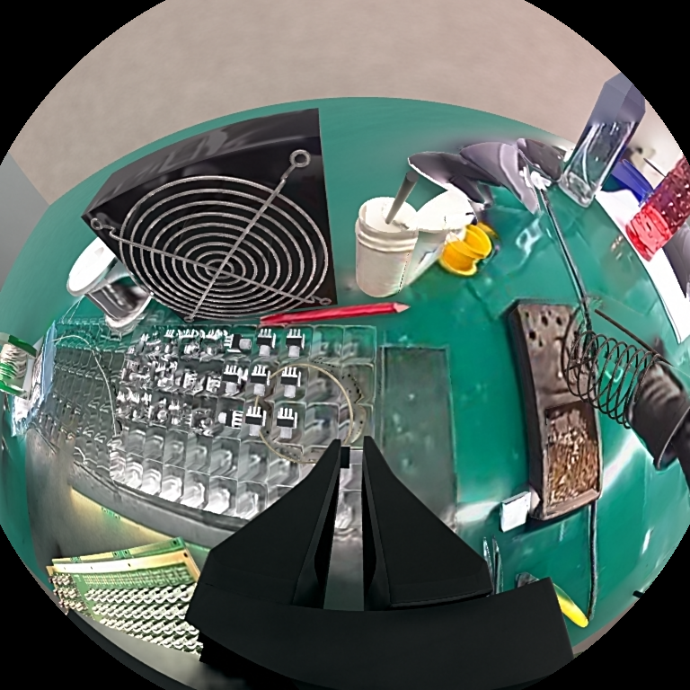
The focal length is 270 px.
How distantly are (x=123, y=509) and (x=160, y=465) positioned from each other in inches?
2.42

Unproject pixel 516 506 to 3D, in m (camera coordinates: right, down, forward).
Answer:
(0.106, 0.100, 0.121)

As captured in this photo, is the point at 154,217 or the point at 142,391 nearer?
the point at 154,217

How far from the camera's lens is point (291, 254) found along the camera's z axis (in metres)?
0.157

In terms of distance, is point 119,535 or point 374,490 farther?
point 119,535

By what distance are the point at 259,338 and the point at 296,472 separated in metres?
0.084

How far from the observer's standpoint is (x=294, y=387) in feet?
0.496

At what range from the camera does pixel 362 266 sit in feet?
0.531

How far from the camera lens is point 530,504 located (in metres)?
0.124

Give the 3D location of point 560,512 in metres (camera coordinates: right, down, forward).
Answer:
(0.138, 0.107, 0.108)

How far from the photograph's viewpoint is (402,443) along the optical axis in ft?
0.480

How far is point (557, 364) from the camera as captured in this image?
146 millimetres

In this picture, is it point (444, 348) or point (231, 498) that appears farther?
point (444, 348)

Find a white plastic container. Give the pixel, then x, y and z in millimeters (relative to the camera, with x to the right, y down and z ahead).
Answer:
[397, 221], at (33, -77, 154)

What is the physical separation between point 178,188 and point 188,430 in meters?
0.140

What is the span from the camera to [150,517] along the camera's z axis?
0.126 meters

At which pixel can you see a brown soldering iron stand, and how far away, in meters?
(562, 355), 0.148 meters

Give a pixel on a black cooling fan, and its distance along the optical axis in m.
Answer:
(203, 207), 0.110 m

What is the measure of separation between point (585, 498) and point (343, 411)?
188 millimetres

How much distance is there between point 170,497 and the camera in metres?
0.128

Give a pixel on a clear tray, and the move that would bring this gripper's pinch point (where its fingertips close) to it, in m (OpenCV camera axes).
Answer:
[77, 398], offset (-0.247, 0.005, 0.045)
